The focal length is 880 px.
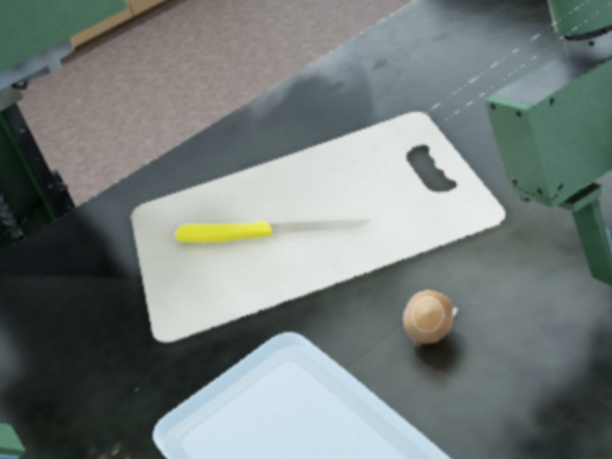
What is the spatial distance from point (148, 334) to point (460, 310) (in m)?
0.256

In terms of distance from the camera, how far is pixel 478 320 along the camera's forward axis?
65.3cm

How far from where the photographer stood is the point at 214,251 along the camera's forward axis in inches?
31.04

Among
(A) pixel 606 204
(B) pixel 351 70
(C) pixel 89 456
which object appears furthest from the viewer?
(B) pixel 351 70

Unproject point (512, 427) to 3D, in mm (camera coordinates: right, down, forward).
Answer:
(136, 130, 572)

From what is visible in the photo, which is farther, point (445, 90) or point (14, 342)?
point (445, 90)

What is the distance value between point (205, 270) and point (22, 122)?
0.377m

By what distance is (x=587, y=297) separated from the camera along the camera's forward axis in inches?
25.41

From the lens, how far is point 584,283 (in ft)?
2.155

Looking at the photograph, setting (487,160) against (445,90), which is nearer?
(487,160)

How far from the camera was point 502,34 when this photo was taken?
98.2 centimetres

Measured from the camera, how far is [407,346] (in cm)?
65.0

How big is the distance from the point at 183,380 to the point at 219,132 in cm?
35.5

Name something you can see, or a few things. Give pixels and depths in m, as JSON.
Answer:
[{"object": "small orange brown onion", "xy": [428, 322], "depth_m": 0.621}, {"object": "knife", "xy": [183, 232], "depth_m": 0.804}, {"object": "white cutting board", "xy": [255, 266], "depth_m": 0.759}]

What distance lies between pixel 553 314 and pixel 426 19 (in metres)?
0.521

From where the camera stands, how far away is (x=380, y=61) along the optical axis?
99.8cm

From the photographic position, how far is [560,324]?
631mm

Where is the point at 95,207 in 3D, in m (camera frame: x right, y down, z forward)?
(-0.211, -0.022, 0.898)
